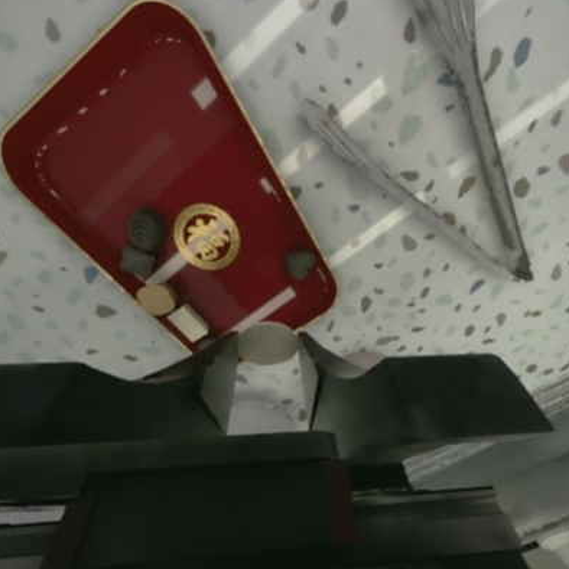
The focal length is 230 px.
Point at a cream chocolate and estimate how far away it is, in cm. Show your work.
Position in the image: (179, 318)
Edge pixels: (177, 310), (203, 336)
Apparent span = √((203 − 177)² + (336 − 310)²) = 37 px
Actual span ≈ 3.5 cm
Distance from the camera = focal length × actual span / apparent span = 230 × 3.5 / 37 = 21.8 cm
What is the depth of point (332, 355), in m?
0.098
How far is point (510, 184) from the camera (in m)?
0.214
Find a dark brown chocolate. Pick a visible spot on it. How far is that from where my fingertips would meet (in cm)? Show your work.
Where the fingertips would meet: at (265, 330), depth ≈ 14.5 cm
Dark brown chocolate: at (145, 237), depth ≈ 18.6 cm
Forward = object depth − fingertip depth = 18.6 − 14.5 = 4.1 cm
Right of the fingertips ≈ -10.4 cm
Down from the fingertips ≈ -7.3 cm
Distance = √(forward² + right² + down²) = √(4.1² + (-10.4)² + (-7.3)²) = 13.4 cm
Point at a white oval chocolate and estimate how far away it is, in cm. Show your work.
Position in the image: (273, 340)
Edge pixels: (238, 343), (298, 343)
Apparent span = 298 − 238 = 60 px
Actual span ≈ 3.8 cm
Distance from the camera = focal length × actual span / apparent span = 230 × 3.8 / 60 = 14.6 cm
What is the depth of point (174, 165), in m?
0.180
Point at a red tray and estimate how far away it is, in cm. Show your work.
Position in the image: (77, 155)
Edge pixels: (108, 277), (255, 130)
Apparent span = √((255 − 108)² + (277 − 130)²) = 208 px
Actual span ≈ 17.0 cm
Distance from the camera = focal length × actual span / apparent span = 230 × 17.0 / 208 = 18.8 cm
